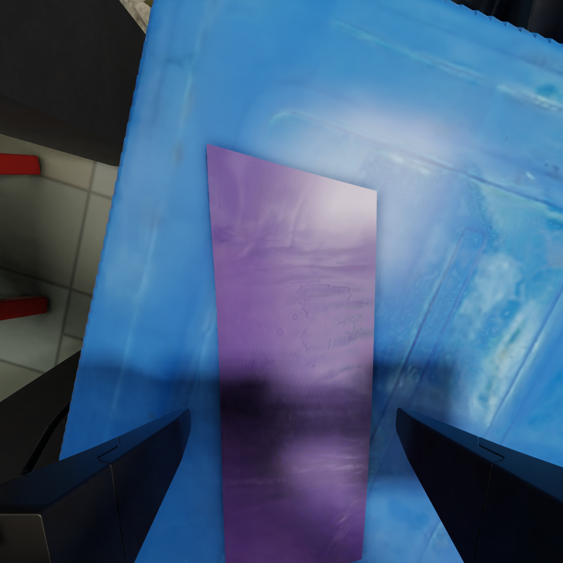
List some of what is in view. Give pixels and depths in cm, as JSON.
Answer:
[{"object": "black cable", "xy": [51, 429], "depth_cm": 24.2}]

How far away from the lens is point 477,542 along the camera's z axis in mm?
87

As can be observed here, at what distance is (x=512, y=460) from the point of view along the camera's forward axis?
3.23 inches

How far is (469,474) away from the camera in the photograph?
0.089m

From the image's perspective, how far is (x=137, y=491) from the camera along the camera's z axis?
9.3 cm

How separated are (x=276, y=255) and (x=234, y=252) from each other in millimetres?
18

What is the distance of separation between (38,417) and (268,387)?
0.380 m

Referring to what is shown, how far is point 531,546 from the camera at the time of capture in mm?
70

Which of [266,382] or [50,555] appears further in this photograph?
[266,382]

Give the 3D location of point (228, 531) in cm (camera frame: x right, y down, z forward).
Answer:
(-2.7, 12.7, 16.2)

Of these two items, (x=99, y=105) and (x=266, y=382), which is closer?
(x=266, y=382)

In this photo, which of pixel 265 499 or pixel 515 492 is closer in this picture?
pixel 515 492

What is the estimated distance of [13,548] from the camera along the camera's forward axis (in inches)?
2.45

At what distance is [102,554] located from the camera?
7.8 centimetres

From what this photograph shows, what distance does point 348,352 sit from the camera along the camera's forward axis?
0.145 metres

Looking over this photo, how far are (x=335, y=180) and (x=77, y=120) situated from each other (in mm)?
276

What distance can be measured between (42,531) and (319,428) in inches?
4.48

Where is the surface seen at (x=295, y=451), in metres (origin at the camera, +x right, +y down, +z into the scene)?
(0.007, 0.082, 0.154)
